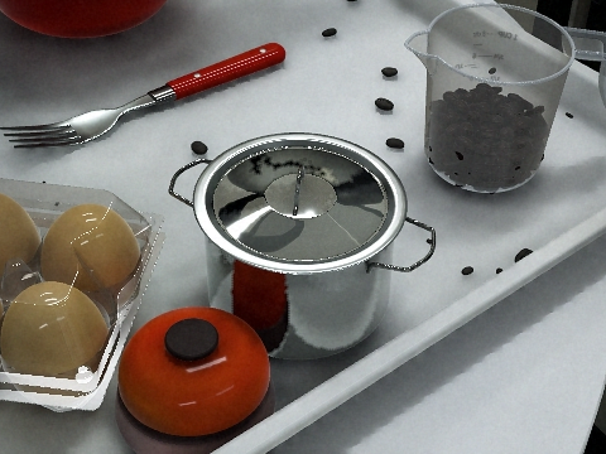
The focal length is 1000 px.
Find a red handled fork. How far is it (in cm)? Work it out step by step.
Pixel: (273, 56)
Edges: (21, 142), (283, 59)
Size in the image = √((283 - 21)² + (142 - 59)²) = 275 px
Physical size ≈ 17.9 cm
Distance from the camera = focal length · physical size / size in the image = 1000 · 17.9 / 275 = 65.1 cm
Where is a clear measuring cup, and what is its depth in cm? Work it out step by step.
Pixel: (525, 66)
Edges: (508, 5), (539, 166)
Size in the image = √((539 - 508)² + (166 - 5)²) = 164 px
Physical size ≈ 9.5 cm
Distance from the camera = focal length · physical size / size in the image = 1000 · 9.5 / 164 = 57.9 cm
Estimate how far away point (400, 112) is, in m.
0.639
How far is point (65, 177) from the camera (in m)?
0.572
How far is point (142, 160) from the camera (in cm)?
58.7
